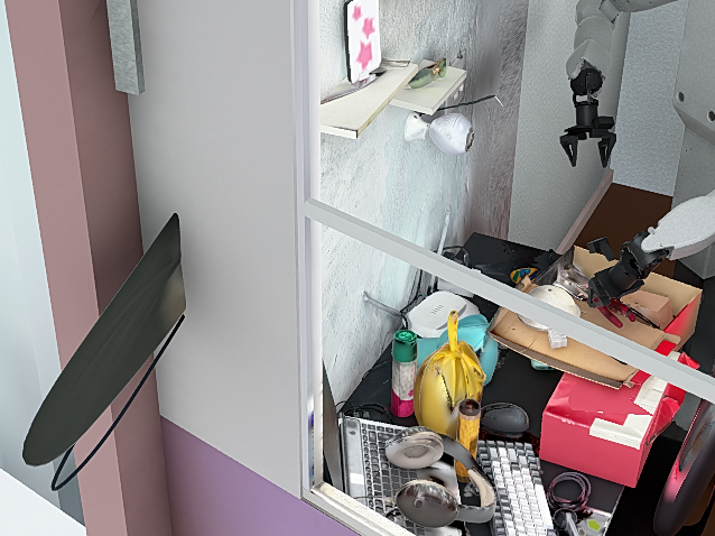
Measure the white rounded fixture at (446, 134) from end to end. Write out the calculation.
Real size ~ 10.1 cm
Edges: (429, 134), (474, 134)
Size in the image = 474 - 429 = 45 px
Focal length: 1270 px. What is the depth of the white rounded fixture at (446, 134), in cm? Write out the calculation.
Depth = focal length * real size / size in the image = 1270 * 10.1 / 45 = 285.0 cm
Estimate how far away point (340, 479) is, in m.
2.361
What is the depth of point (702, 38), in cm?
311.3
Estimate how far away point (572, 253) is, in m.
3.108
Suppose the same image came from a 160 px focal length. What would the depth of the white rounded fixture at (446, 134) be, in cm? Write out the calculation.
Depth = focal length * real size / size in the image = 160 * 10.1 / 45 = 35.9 cm
